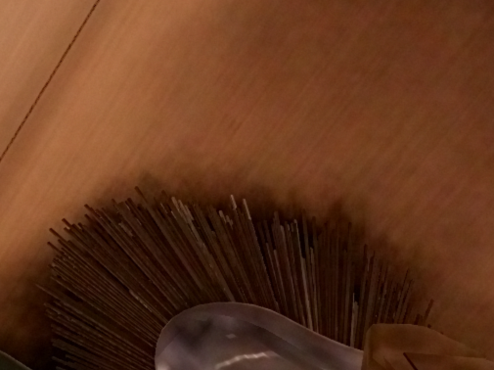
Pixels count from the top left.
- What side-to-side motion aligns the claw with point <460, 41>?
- 7.0 centimeters right.
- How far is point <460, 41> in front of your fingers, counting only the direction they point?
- 10.6 centimeters.
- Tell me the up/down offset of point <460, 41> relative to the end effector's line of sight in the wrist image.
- 1.2 centimeters up.
